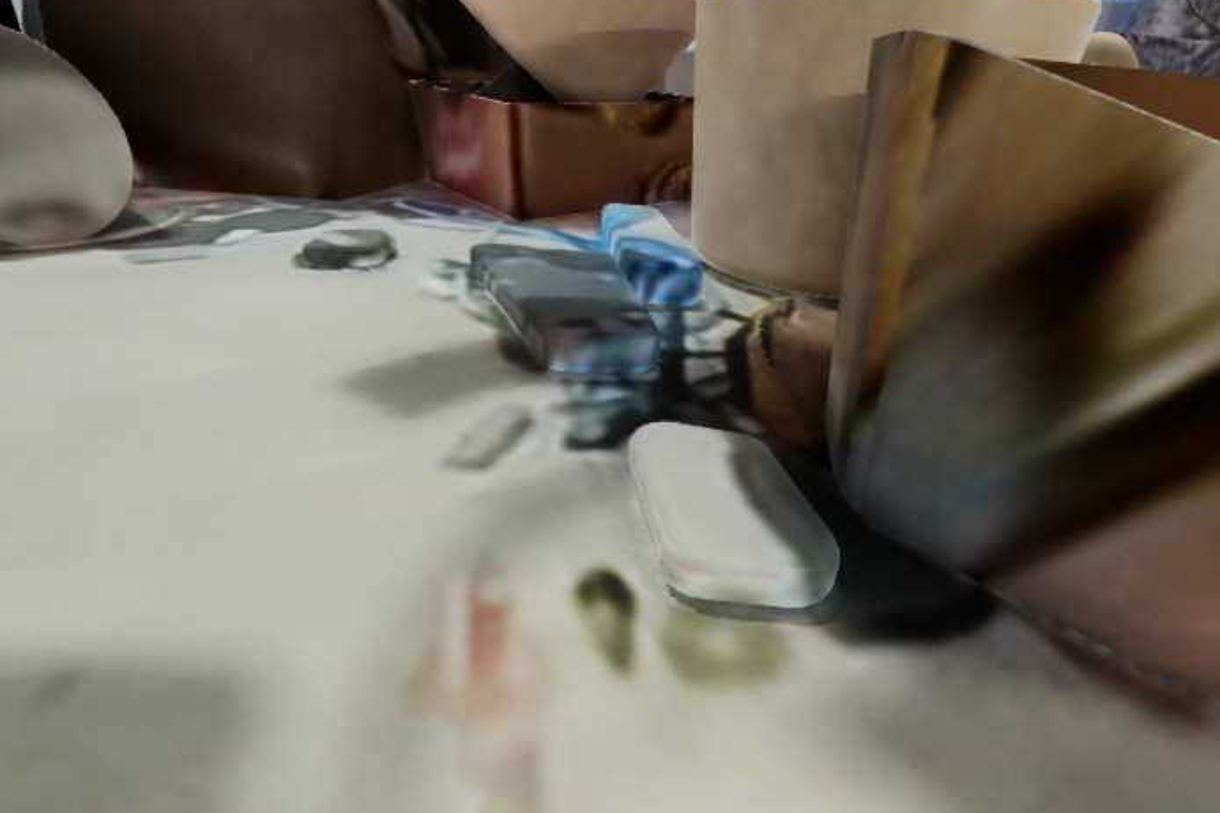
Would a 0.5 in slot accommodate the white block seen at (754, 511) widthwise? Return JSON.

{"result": false}

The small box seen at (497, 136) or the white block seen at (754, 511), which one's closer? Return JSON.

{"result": "white block"}

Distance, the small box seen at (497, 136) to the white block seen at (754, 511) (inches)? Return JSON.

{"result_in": 9.0}

